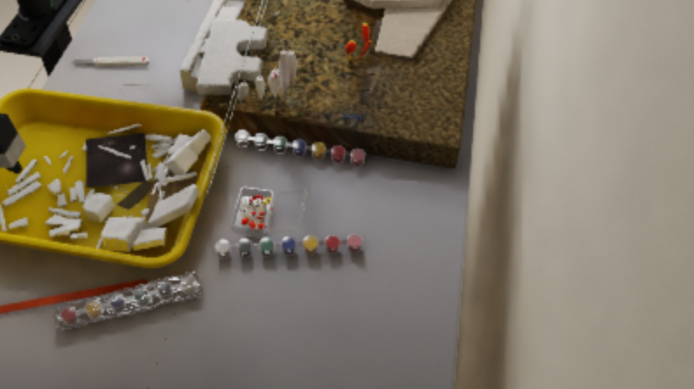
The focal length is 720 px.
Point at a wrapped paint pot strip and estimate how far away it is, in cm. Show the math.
Location: (139, 298)
Opposite edges: (53, 320), (202, 281)
Size in pixels = √((202 - 53)² + (320 - 281)²) = 154 px
True size ≈ 20.6 cm
Distance from the camera = focal length × true size / size in pixels = 720 × 20.6 / 154 = 96.3 cm
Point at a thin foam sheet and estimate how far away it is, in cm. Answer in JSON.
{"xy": [412, 32], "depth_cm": 126.2}
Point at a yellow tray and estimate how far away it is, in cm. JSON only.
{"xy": [42, 118], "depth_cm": 123.3}
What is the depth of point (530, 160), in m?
1.12
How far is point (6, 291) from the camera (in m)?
1.03
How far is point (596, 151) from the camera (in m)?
0.74
